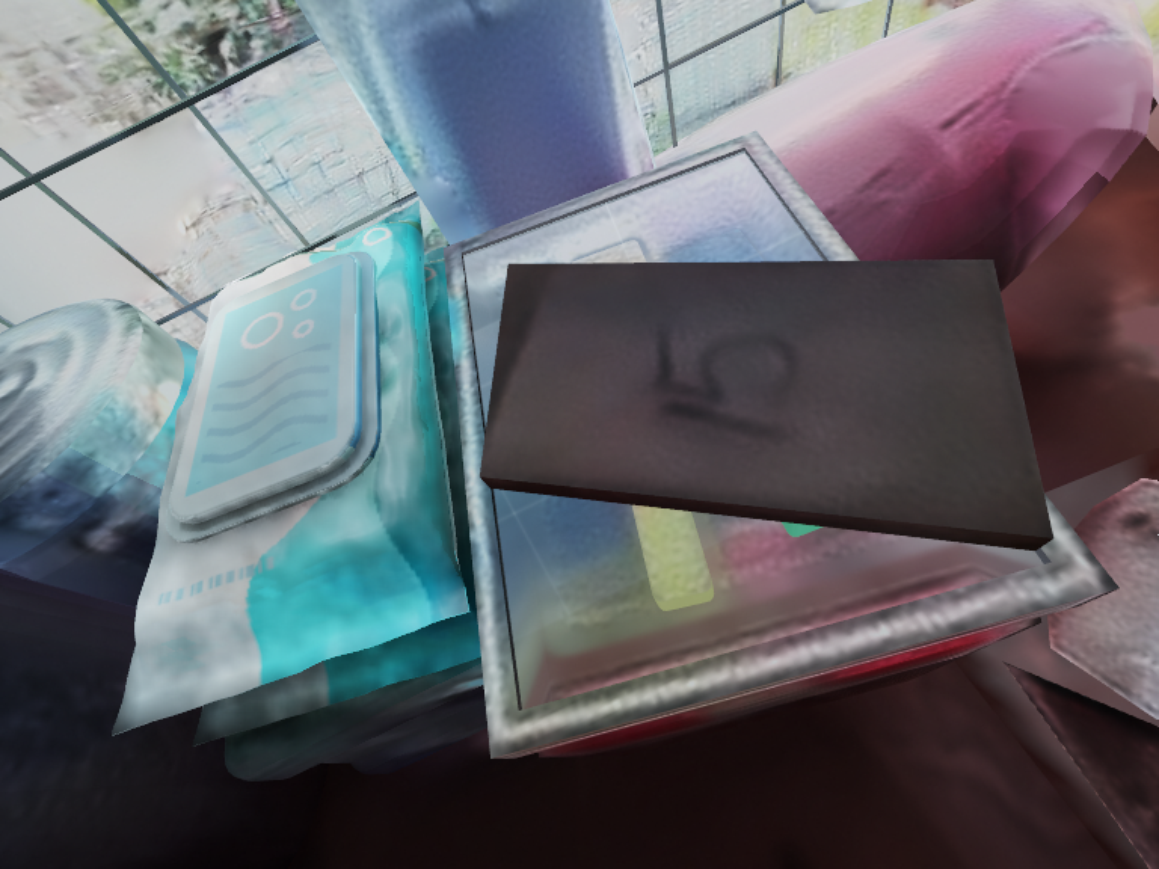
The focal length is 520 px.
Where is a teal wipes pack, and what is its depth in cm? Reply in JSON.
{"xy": [320, 439], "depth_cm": 13.6}
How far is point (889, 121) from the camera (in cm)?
19.3
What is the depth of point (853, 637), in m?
0.08
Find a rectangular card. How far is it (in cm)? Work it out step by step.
Location: (873, 355)
Edge pixels: (496, 346), (1024, 406)
Apparent size = √((1024 - 496)² + (406 - 346)²) = 531 px
Actual size ≈ 10.8 cm
Distance from the camera = focal length · actual size / apparent size = 520 · 10.8 / 531 = 10.6 cm
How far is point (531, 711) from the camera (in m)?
0.09
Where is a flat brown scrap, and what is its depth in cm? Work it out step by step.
Location: (1122, 761)
Edge pixels: (1077, 766), (1143, 719)
Apparent size = √((1143 - 1077)² + (766 - 719)²) = 81 px
Actual size ≈ 2.5 cm
Distance from the camera = focal length · actual size / apparent size = 520 · 2.5 / 81 = 16.0 cm
